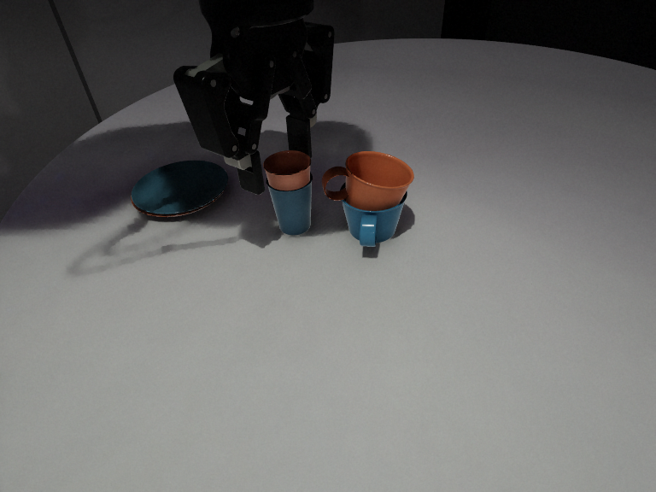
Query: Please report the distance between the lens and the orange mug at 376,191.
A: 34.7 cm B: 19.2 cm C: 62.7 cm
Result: A: 34.7 cm
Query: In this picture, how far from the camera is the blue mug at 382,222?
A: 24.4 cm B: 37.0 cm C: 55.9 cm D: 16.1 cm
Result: B: 37.0 cm
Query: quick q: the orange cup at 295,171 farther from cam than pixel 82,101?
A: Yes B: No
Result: B: No
